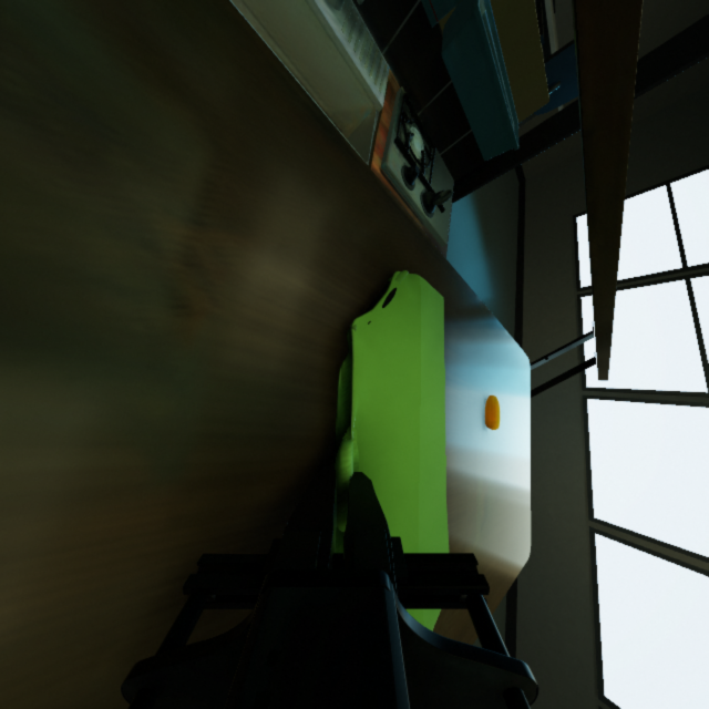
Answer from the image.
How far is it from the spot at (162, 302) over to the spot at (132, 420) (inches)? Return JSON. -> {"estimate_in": 1.8}
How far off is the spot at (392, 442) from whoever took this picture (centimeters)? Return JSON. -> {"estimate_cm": 14.7}
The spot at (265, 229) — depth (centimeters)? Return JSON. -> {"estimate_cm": 11.2}
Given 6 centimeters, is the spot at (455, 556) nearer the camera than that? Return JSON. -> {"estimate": false}
